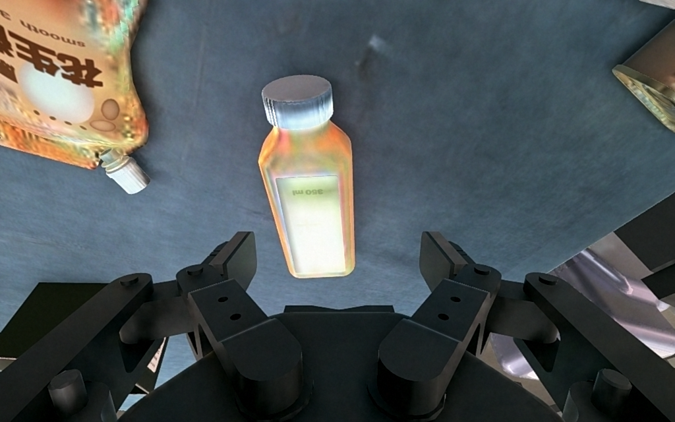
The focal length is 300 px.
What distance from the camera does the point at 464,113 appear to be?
0.208 m

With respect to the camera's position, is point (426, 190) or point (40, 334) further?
point (40, 334)

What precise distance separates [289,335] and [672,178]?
35.7cm

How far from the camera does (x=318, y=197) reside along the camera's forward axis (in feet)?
0.666

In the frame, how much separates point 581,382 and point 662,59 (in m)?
0.194

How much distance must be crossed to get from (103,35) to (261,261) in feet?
0.726

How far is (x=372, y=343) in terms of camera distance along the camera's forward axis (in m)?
0.070

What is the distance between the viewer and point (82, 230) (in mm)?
277

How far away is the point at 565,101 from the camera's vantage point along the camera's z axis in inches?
8.05

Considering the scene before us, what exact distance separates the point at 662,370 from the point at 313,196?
16.9 centimetres

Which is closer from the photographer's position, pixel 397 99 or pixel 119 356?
pixel 119 356

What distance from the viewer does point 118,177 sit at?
8.23 inches

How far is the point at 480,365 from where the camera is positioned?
0.209 feet

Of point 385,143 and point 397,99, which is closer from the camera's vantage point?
point 397,99

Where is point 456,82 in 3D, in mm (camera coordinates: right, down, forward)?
(77, -83, 194)

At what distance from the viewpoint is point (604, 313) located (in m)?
0.079

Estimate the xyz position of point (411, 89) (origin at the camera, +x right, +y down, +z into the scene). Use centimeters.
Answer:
(4.9, -8.0, 19.6)

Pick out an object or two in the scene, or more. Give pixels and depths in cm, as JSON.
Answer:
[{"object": "orange bottle", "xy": [293, 170], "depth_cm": 18.8}]
